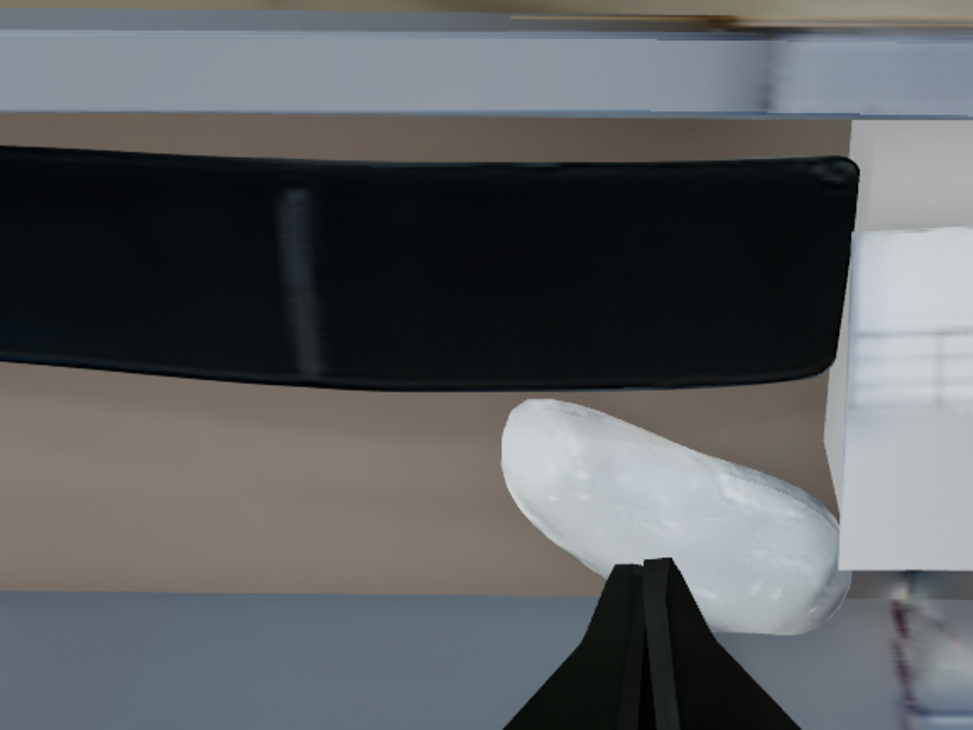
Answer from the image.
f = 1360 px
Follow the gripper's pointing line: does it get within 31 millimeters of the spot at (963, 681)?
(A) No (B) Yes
A

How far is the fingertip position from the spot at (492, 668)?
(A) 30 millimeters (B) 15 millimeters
A

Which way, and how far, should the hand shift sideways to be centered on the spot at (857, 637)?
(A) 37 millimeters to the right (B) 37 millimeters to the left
A

